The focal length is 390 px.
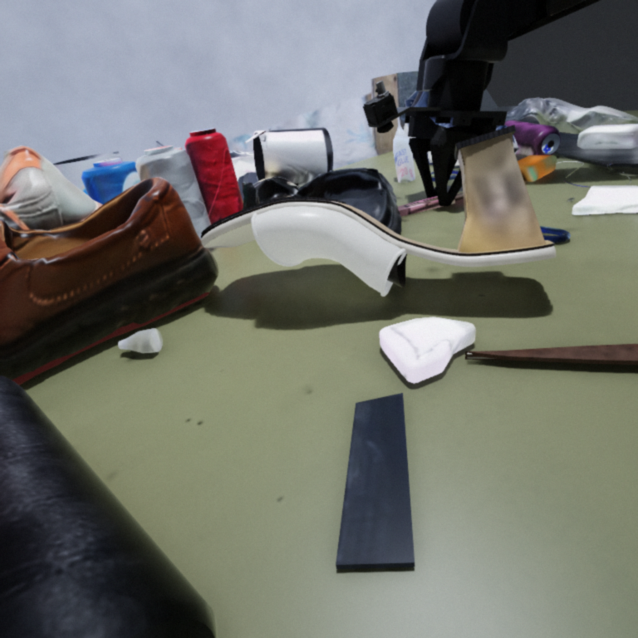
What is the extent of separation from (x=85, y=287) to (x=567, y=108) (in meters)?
0.914

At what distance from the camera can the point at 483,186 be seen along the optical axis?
24.6 cm

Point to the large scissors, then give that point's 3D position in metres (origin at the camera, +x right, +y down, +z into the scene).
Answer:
[620, 350], at (0.153, 0.016, 0.200)

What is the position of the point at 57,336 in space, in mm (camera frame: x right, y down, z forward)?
(-177, 12, 265)

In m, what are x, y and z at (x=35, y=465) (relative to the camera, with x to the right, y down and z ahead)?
(-0.087, 0.045, 0.120)

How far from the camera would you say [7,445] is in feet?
0.416

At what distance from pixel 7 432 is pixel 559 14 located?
21.45 inches

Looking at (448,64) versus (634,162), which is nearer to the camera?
(448,64)

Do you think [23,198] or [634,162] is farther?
[634,162]

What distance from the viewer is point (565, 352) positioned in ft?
0.671

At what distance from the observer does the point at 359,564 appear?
0.434 feet

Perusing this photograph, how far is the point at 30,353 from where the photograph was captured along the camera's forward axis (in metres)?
0.256

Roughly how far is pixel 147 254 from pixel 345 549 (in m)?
0.240

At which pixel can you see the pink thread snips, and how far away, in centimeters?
(420, 207), 46.6 centimeters

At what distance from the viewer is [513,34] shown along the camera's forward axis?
40.9 centimetres

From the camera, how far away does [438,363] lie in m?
0.207

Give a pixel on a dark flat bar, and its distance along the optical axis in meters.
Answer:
(365,544), 0.138 meters

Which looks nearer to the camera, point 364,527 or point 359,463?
point 364,527

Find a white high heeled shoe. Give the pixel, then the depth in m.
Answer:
(293, 220), 0.248 m

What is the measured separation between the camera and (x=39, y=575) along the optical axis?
0.085m

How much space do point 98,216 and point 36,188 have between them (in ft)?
0.197
